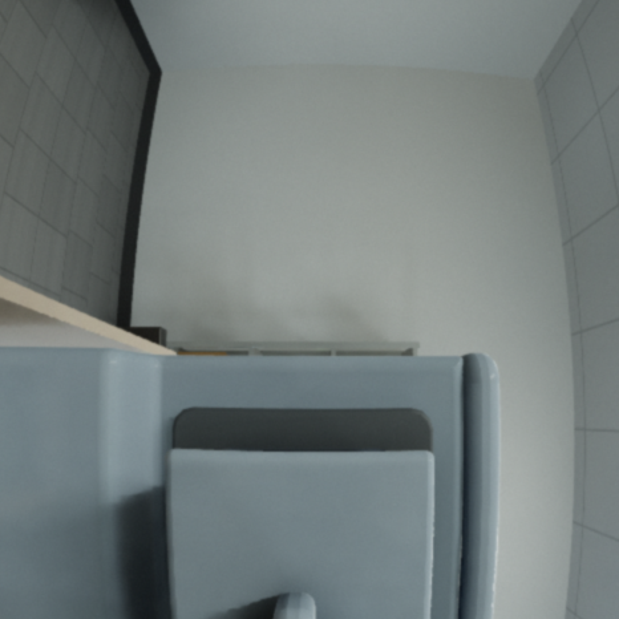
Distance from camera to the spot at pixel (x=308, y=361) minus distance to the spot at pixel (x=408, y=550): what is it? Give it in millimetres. About 51 millimeters.
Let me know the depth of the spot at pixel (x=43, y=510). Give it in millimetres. About 109 millimeters.
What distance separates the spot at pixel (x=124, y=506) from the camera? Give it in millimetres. About 114 millimeters.
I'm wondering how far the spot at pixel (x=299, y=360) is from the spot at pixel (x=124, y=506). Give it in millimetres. About 60 millimeters.
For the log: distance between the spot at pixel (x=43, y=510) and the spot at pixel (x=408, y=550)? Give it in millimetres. About 90 millimeters.
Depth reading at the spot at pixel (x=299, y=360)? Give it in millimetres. About 134 millimeters.
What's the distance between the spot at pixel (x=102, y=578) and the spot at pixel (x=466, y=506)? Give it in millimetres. About 97 millimeters.
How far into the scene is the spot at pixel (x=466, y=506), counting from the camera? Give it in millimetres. About 124 millimeters.
